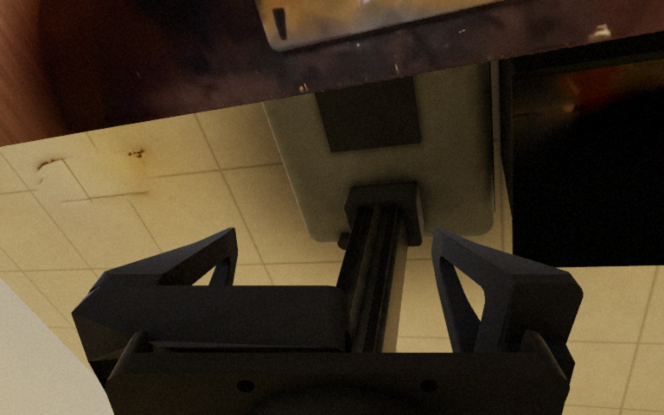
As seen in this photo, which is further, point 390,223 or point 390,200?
point 390,200

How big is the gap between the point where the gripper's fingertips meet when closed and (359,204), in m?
0.74

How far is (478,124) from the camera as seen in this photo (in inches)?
33.47

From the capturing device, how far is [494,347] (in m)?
0.13

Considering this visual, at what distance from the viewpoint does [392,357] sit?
0.314 feet

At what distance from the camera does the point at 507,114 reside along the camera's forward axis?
0.81 metres

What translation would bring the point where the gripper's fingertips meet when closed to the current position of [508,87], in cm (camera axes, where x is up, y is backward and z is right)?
(22.7, -56.7, 31.2)

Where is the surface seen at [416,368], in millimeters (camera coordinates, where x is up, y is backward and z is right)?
(-35, -93, 18)

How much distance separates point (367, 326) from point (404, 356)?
0.59 m

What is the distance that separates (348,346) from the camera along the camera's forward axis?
10.6 cm

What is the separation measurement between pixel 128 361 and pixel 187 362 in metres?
0.01

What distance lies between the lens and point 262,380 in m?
0.09

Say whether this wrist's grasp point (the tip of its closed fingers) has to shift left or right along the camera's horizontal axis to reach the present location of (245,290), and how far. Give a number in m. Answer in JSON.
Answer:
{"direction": "left", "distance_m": 0.024}

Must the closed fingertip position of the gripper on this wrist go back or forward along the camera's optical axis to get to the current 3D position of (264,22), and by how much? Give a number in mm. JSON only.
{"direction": "forward", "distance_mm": 88}

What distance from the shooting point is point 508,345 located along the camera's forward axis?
4.93 inches

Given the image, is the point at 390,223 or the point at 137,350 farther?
the point at 390,223

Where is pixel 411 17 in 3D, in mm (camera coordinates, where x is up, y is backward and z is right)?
(117, -264, 49)

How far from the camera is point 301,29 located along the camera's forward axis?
283 mm

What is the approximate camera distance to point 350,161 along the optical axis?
963mm

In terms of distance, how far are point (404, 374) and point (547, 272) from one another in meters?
0.06

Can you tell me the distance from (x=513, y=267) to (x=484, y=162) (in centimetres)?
82.9

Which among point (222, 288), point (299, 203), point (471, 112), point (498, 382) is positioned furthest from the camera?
point (299, 203)

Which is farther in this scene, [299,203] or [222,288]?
[299,203]

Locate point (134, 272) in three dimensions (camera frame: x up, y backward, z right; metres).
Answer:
(-0.018, -0.121, -0.056)

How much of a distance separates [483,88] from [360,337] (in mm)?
513

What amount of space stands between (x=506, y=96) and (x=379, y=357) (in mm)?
834

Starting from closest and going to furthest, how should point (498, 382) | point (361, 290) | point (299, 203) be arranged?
point (498, 382) < point (361, 290) < point (299, 203)
